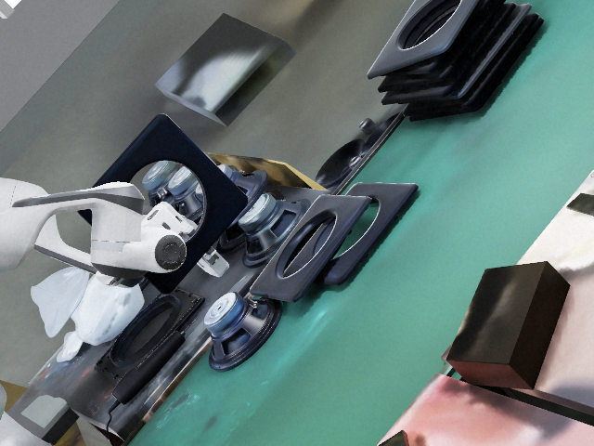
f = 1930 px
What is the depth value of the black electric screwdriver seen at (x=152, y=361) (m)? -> 4.27 m.
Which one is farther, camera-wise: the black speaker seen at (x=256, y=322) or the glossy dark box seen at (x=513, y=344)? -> The black speaker.
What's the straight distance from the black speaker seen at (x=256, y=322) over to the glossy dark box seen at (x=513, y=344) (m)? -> 1.02 m.
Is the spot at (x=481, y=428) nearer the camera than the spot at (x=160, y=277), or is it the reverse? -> The spot at (x=481, y=428).
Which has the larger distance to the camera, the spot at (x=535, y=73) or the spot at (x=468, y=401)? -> The spot at (x=535, y=73).
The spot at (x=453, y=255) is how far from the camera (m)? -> 3.71 m.
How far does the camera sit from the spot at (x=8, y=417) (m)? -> 4.34 m.
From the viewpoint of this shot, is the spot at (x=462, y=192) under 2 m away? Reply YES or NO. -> NO.
